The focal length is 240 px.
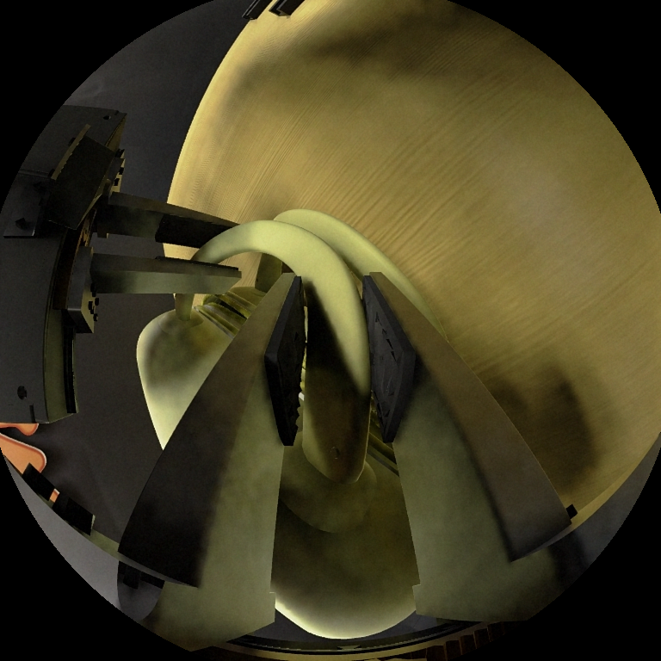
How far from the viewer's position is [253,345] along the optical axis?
0.119 ft

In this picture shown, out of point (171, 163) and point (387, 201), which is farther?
point (171, 163)

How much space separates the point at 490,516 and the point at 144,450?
1.847 ft

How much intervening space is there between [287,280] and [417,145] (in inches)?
5.64

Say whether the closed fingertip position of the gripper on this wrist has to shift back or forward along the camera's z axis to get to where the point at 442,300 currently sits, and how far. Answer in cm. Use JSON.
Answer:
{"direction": "forward", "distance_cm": 6.2}

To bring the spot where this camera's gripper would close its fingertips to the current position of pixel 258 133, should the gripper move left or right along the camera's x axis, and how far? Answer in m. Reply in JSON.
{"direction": "left", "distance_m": 0.092}

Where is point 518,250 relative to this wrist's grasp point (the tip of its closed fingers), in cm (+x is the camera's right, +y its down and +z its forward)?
(10.5, -3.9, 2.3)

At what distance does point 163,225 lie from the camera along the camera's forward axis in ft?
0.31

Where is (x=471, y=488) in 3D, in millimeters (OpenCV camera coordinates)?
(14, 15, 17)

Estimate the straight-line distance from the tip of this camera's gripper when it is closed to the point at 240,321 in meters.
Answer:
0.10

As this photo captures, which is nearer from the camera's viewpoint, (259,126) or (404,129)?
(404,129)

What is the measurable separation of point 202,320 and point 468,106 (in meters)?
0.23

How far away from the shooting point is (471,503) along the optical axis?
0.02 m

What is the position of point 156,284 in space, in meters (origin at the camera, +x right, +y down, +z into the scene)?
(-0.082, -0.022, 0.092)

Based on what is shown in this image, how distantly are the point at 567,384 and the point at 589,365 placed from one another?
19mm

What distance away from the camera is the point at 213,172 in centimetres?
31.7

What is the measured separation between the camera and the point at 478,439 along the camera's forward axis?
20 mm

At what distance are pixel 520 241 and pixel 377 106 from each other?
5.77 inches

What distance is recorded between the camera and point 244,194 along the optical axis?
0.26 m

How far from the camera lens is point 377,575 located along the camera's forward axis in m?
0.04

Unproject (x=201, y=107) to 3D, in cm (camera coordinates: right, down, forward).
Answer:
(-31.2, -54.1, 34.4)

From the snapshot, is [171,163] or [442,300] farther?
[171,163]

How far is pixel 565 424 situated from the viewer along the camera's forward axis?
93mm

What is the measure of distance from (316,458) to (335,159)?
0.21m

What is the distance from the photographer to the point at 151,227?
9.3 centimetres

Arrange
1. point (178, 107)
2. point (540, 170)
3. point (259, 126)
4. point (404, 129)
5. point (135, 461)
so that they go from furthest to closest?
point (178, 107), point (135, 461), point (259, 126), point (404, 129), point (540, 170)

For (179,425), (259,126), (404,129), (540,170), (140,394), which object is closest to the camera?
(179,425)
